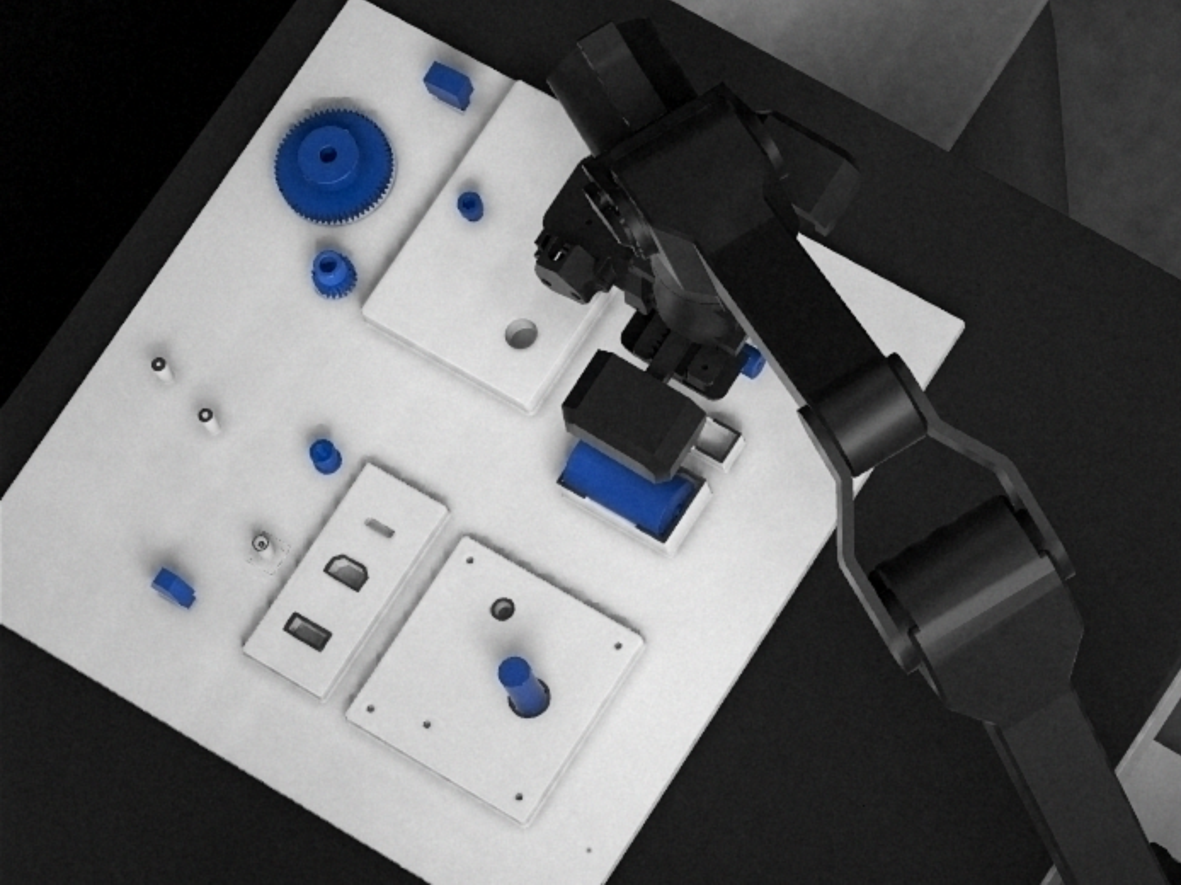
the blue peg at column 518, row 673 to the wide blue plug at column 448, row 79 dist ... 0.3 metres
